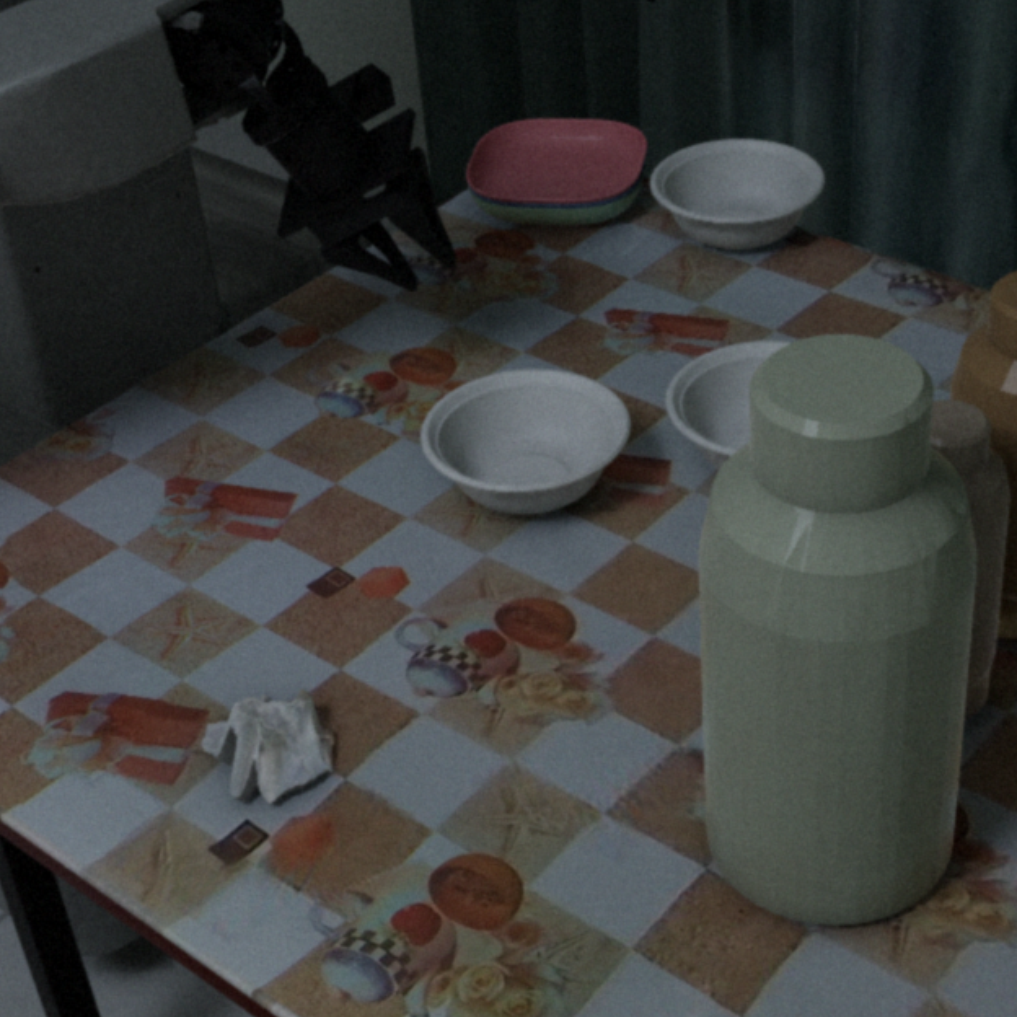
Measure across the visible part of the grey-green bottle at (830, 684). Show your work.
Actual size: about 12.5 cm
Edges: (702, 682), (966, 687)
Size in pixels = sqrt((966 - 702)^2 + (687 - 682)^2) = 264 px
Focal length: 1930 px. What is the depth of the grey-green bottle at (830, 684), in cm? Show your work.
Distance = focal length * actual size / size in pixels = 1930 * 12.5 / 264 = 91.4 cm
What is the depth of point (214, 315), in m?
1.57
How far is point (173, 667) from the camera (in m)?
1.16
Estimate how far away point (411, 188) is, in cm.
125.1
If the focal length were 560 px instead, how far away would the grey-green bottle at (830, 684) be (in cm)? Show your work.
Distance = focal length * actual size / size in pixels = 560 * 12.5 / 264 = 26.5 cm
